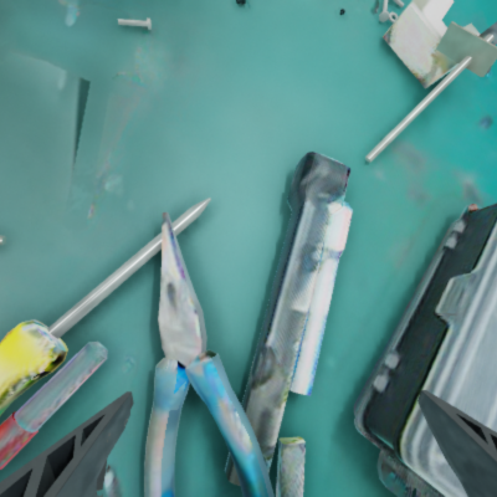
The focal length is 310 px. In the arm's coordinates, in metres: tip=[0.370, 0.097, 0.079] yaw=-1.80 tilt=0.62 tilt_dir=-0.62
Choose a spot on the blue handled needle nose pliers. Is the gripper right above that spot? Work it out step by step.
Blue handled needle nose pliers: pixel (252, 475)
Spot straight below the gripper: (228, 358)
Offset right in the picture ≈ 0.005 m
Offset up in the picture ≈ -0.039 m
Picture right, in the arm's axes = (cos(yaw), sin(yaw)) = (cos(-1.80), sin(-1.80)) = (-0.227, -0.974)
Picture up, in the arm's axes = (-sin(yaw), cos(yaw)) = (0.974, -0.227)
Move = offset right · picture right + offset up · picture up = 0.005 · (-0.227, -0.974) + (-0.039) · (0.974, -0.227) = (-0.039, 0.004) m
New position = tip + move = (0.370, 0.097) + (-0.039, 0.004) = (0.331, 0.101) m
Distance to move = √((-0.039)² + 0.004²) = 0.039 m
Lined up (within 0.02 m)? 0.039 ≥ 0.02, so no
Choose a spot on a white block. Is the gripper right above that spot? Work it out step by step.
White block: pixel (425, 30)
Spot straight below the gripper: (228, 358)
Offset right in the picture ≈ 0.121 m
Offset up in the picture ≈ 0.202 m
Picture right, in the arm's axes = (cos(yaw), sin(yaw)) = (cos(-1.80), sin(-1.80)) = (-0.227, -0.974)
Picture up, in the arm's axes = (-sin(yaw), cos(yaw)) = (0.974, -0.227)
Move = offset right · picture right + offset up · picture up = 0.121 · (-0.227, -0.974) + 0.202 · (0.974, -0.227) = (0.169, -0.164) m
New position = tip + move = (0.370, 0.097) + (0.169, -0.164) = (0.539, -0.067) m
Distance to move = √(0.169² + (-0.164)²) = 0.235 m
Lined up (within 0.02 m)? 0.235 ≥ 0.02, so no
